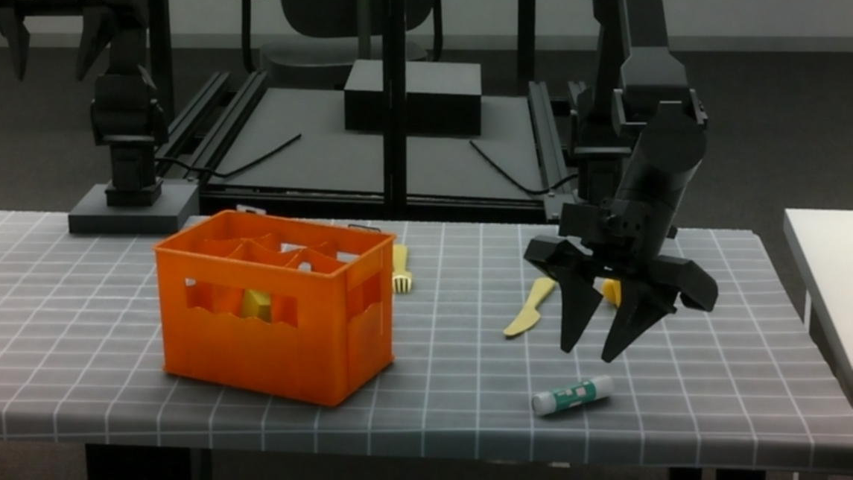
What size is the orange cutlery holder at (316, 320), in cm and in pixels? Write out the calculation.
True size ≈ 22.6 cm
Edges: (157, 282), (391, 324)
Size in pixels = sqrt((391 - 157)^2 + (324 - 282)^2) = 238 px
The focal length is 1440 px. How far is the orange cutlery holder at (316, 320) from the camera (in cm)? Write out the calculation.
Depth = focal length * true size / size in pixels = 1440 * 22.6 / 238 = 136.7 cm
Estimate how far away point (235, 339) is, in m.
1.338
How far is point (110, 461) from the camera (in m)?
1.909
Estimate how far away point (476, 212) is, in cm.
202.0
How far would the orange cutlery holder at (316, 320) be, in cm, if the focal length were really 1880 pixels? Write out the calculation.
Depth = focal length * true size / size in pixels = 1880 * 22.6 / 238 = 178.5 cm
